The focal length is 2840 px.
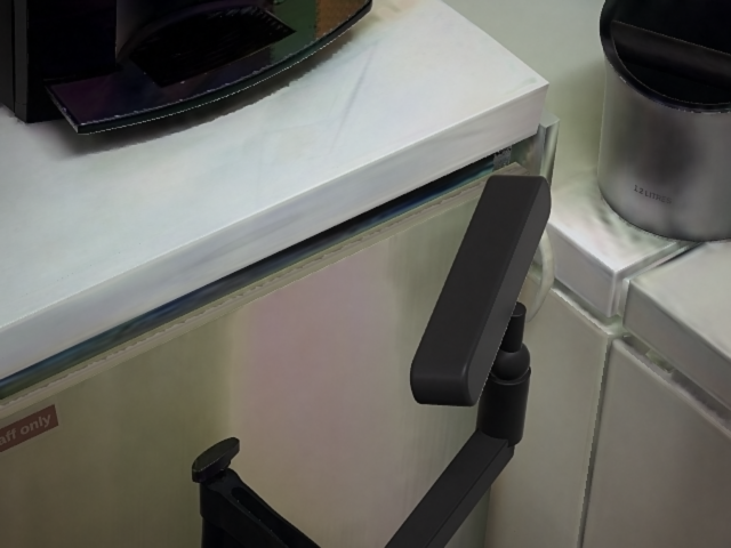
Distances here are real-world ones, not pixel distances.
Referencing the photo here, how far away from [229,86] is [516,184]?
0.49m

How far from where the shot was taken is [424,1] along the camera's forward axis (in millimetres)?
2251

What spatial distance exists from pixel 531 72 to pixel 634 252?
0.17m

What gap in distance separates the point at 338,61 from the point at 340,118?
0.243 feet

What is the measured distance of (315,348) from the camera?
218.8 centimetres

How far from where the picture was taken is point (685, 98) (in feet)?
7.59

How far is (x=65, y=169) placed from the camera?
2056 millimetres

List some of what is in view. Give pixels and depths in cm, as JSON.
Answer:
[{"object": "grey container", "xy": [653, 178], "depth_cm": 220.4}]

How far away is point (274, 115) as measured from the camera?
6.960 feet

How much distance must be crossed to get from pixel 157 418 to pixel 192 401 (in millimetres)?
33

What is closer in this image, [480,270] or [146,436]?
[480,270]

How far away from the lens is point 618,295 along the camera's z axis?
2.22 m

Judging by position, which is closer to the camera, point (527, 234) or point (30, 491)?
point (527, 234)

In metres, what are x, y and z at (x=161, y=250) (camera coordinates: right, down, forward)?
(-0.143, -0.016, 1.991)

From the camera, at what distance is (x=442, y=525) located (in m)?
1.58

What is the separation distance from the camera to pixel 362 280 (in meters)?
2.18

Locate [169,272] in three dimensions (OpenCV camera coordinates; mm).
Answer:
(-138, -1, 2003)
